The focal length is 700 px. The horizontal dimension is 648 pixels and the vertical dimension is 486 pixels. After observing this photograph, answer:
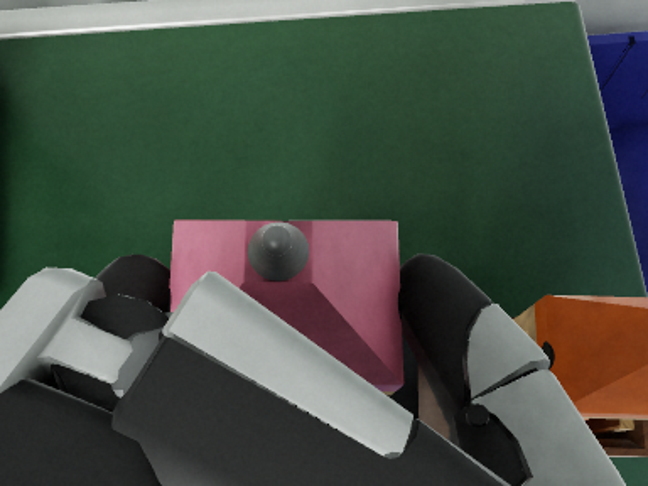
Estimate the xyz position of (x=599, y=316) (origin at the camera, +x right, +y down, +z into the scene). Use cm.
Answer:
(7.0, 1.9, 18.0)

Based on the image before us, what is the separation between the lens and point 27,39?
0.437 m

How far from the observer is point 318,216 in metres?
0.407

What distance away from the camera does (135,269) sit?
0.134 m

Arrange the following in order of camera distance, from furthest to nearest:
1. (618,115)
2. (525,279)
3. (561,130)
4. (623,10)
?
(618,115) > (623,10) > (561,130) > (525,279)

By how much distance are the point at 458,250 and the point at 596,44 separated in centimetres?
22.5

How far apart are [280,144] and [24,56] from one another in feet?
0.559

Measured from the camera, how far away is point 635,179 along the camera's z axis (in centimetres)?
62.1

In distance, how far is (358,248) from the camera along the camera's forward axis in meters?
0.119

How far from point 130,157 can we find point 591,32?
37.9cm

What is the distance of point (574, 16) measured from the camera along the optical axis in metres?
0.453

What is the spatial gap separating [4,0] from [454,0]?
30.0 cm

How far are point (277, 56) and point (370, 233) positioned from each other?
336mm

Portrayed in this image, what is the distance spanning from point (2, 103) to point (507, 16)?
0.319 metres

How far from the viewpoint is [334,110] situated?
42.8 cm

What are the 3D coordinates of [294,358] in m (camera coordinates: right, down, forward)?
(-0.002, 0.009, 0.056)

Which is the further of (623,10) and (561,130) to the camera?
(623,10)

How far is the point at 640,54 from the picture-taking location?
1.758 ft

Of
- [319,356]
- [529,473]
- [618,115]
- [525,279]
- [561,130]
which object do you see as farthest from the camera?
[618,115]

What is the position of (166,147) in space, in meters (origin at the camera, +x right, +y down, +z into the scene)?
(-0.094, -0.057, 0.417)

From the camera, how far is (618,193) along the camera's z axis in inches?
16.47

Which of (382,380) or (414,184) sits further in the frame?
(414,184)

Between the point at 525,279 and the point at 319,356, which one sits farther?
the point at 525,279
